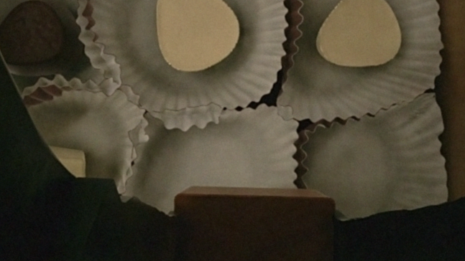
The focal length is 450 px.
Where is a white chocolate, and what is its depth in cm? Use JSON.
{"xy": [378, 32], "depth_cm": 18.1}
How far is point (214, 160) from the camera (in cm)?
18.9
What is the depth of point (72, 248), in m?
0.033
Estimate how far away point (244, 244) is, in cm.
10.2
